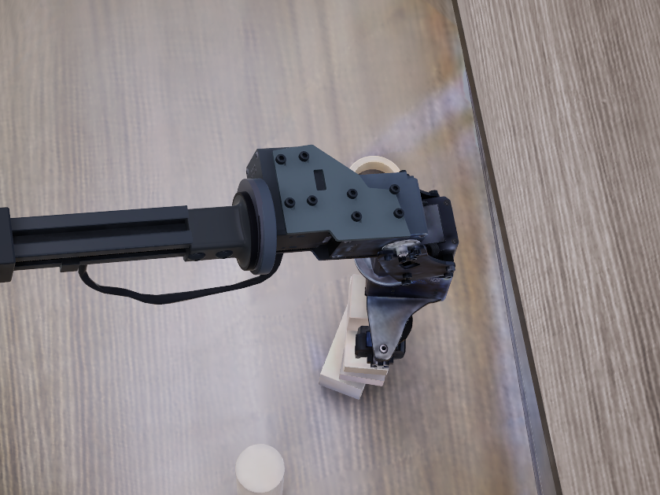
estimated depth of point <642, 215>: 35.2 in
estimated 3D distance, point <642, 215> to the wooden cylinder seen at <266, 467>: 10.8 in
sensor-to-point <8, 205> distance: 40.2 in
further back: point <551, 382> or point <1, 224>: point <551, 382>
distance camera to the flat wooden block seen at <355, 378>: 37.4 in
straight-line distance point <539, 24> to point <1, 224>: 15.8 in
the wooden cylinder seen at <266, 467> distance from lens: 34.6 in
